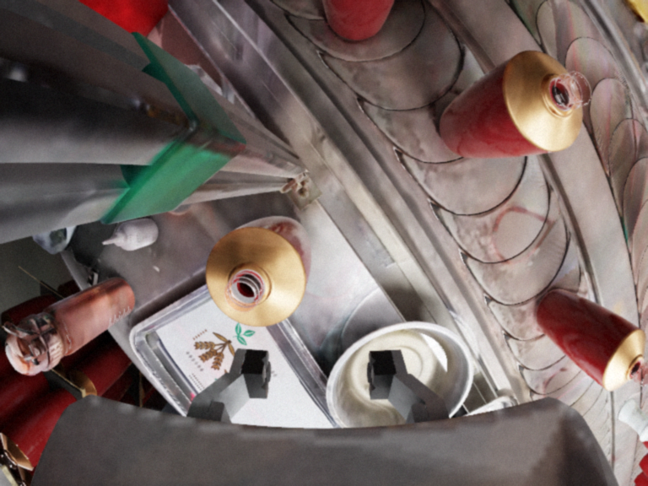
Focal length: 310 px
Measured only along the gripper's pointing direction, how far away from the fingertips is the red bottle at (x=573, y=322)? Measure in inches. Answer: Roughly 4.4 in.
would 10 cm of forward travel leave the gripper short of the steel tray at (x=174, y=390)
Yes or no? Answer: Yes
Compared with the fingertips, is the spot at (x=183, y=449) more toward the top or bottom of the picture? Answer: The spot at (x=183, y=449) is nearer the bottom of the picture than the fingertips.
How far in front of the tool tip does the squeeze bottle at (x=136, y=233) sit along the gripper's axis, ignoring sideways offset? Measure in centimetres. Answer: Something like 20.4 cm.
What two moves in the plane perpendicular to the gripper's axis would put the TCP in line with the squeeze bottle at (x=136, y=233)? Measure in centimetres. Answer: The in-plane displacement from the gripper axis to the squeeze bottle at (x=136, y=233) amounts to 23.0 cm to the left and 2.0 cm down.
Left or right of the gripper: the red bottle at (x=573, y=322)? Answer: The answer is right.
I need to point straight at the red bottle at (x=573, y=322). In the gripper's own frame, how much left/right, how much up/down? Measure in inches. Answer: Move the gripper 12.1 in to the right and 3.8 in down.
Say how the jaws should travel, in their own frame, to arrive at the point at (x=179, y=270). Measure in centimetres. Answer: Using the gripper's own axes, the move from the fingertips to the point at (x=179, y=270) is 20.1 cm to the left, 9.3 cm down and 24.3 cm forward.
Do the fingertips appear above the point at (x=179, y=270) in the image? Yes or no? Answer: No.
